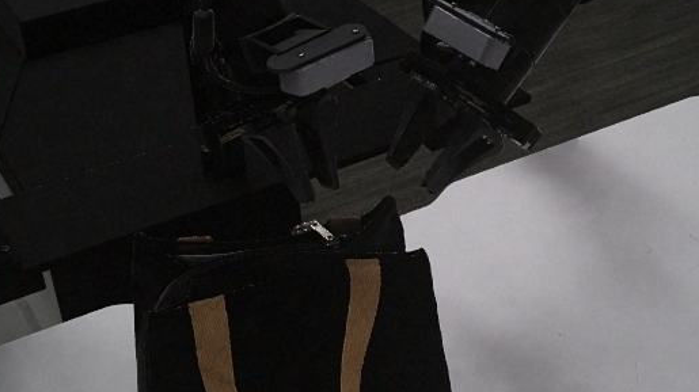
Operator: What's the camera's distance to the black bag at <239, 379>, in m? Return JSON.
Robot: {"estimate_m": 0.89}
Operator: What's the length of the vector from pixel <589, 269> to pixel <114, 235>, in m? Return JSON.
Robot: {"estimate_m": 0.50}
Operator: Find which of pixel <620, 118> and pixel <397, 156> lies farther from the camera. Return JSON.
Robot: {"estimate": "pixel <620, 118>"}
